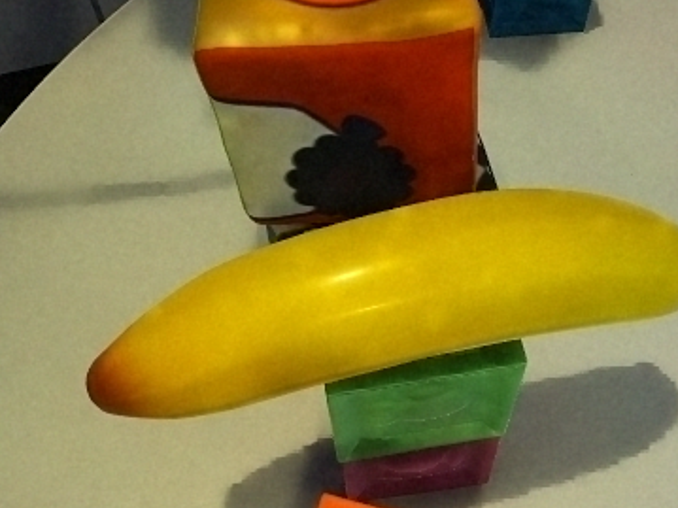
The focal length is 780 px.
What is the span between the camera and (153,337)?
0.190 meters

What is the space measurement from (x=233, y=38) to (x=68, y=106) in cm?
24.7

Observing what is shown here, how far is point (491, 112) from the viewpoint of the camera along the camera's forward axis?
0.402m

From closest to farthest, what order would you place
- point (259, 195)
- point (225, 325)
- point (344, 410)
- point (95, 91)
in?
point (225, 325) < point (344, 410) < point (259, 195) < point (95, 91)

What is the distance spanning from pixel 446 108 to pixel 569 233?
5.5 centimetres

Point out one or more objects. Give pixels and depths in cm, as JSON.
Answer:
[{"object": "banana", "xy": [423, 274], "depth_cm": 17.8}]

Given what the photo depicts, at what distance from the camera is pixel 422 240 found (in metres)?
0.181

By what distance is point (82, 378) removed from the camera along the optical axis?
33.0 cm

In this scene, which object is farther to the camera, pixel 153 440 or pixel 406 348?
pixel 153 440

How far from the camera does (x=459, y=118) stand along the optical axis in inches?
8.69

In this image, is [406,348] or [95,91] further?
[95,91]

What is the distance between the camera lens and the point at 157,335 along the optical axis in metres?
0.189

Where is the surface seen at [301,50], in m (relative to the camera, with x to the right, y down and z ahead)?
(-0.010, -0.053, 0.205)

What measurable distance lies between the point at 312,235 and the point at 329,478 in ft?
0.457

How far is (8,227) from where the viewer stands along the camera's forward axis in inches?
14.90

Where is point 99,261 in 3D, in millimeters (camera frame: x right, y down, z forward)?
(-110, 3, 364)

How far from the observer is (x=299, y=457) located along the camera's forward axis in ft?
0.997

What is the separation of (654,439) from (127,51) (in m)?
0.339
